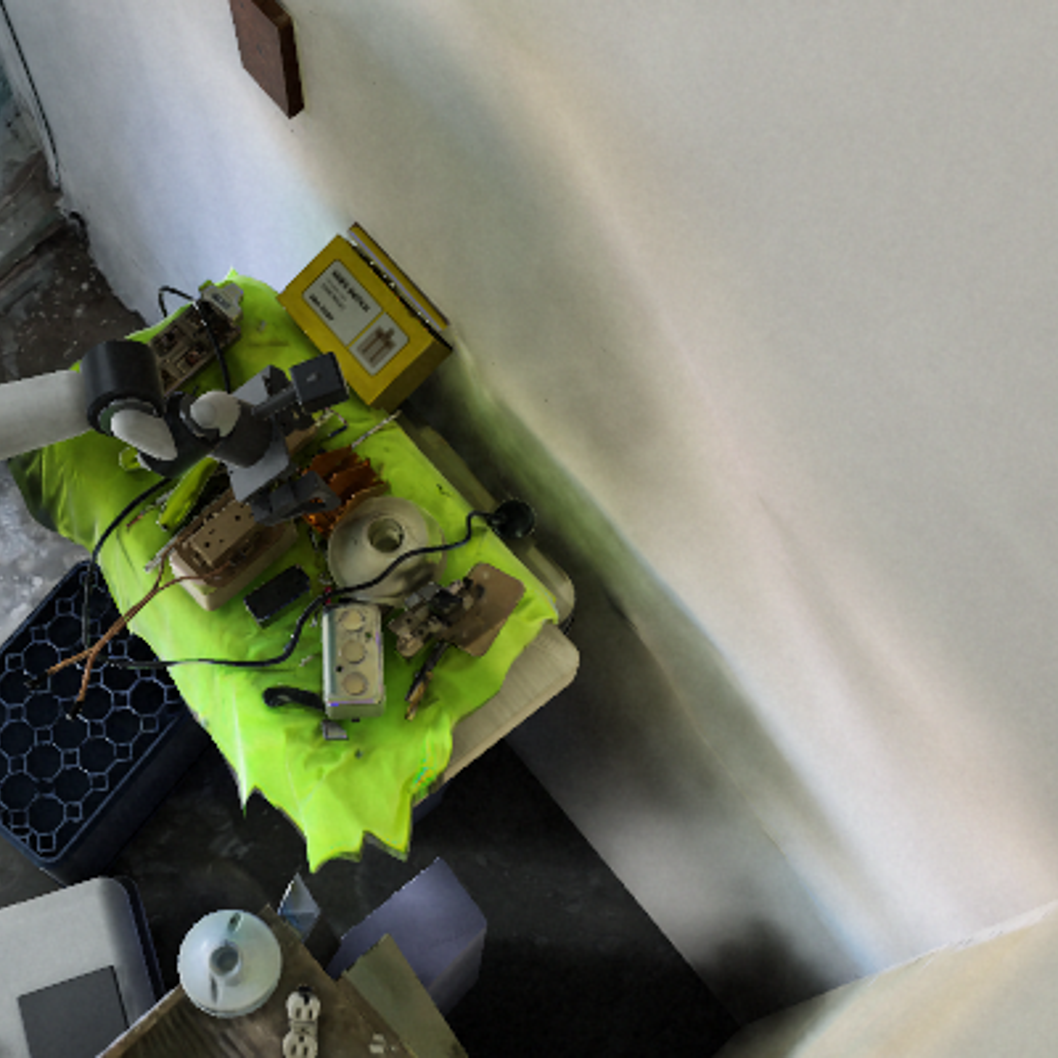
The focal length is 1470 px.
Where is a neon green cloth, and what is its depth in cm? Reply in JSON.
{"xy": [289, 776], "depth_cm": 136.7}
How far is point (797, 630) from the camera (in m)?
1.20
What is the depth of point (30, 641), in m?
2.36
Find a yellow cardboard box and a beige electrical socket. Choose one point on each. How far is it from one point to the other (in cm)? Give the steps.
Yellow cardboard box: at (392, 339), depth ≈ 146.4 cm
Beige electrical socket: at (207, 556), depth ≈ 135.5 cm
Gap in the image plane ≈ 27.6 cm
Depth gap = 146.4 − 135.5 = 10.9 cm
Total distance = √(gap in the image plane² + depth gap²) = √(27.6² + 10.9²) = 29.7 cm
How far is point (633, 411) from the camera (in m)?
1.21
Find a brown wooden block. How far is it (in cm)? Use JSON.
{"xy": [276, 62], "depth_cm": 135.4}
